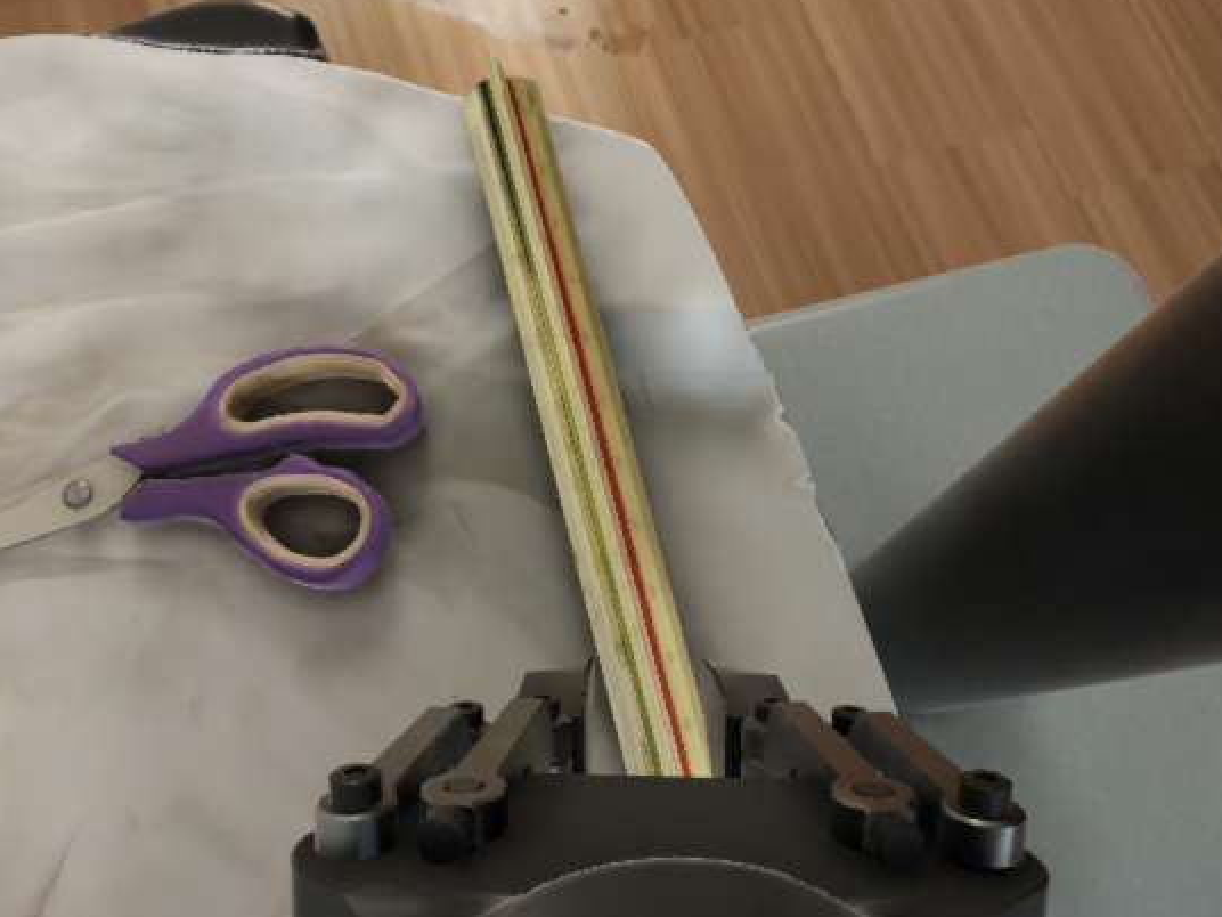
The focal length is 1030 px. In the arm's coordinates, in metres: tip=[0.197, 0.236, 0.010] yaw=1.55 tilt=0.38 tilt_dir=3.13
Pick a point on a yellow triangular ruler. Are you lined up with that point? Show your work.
Yellow triangular ruler: pixel (559, 336)
Going straight down, the gripper lands at: (643, 686)
Gap right in the picture ≈ -0.026 m
Gap up in the picture ≈ 0.100 m
Picture right, in the arm's axes = (cos(yaw), sin(yaw)) = (cos(1.55), sin(1.55)) = (0.021, 1.000)
Picture up, in the arm's axes = (-sin(yaw), cos(yaw)) = (-1.000, 0.021)
Move = gap right · picture right + gap up · picture up = -0.026 · (0.021, 1.000) + 0.100 · (-1.000, 0.021) = (-0.101, -0.024) m
Target = tip + move = (0.197, 0.236) + (-0.101, -0.024) = (0.096, 0.212) m
Distance to move = √((-0.101)² + (-0.024)²) = 0.104 m
Lined up (within 0.02 m)? 0.104 ≥ 0.02, so no
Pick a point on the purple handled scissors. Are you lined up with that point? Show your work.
Purple handled scissors: pixel (106, 482)
Going straight down, the gripper lands at: (643, 686)
Gap right in the picture ≈ -0.166 m
Gap up in the picture ≈ 0.063 m
Picture right, in the arm's axes = (cos(yaw), sin(yaw)) = (cos(1.55), sin(1.55)) = (0.021, 1.000)
Picture up, in the arm's axes = (-sin(yaw), cos(yaw)) = (-1.000, 0.021)
Move = gap right · picture right + gap up · picture up = -0.166 · (0.021, 1.000) + 0.063 · (-1.000, 0.021) = (-0.066, -0.165) m
Target = tip + move = (0.197, 0.236) + (-0.066, -0.165) = (0.131, 0.071) m
Distance to move = √((-0.066)² + (-0.165)²) = 0.178 m
Lined up (within 0.02 m)? 0.178 ≥ 0.02, so no
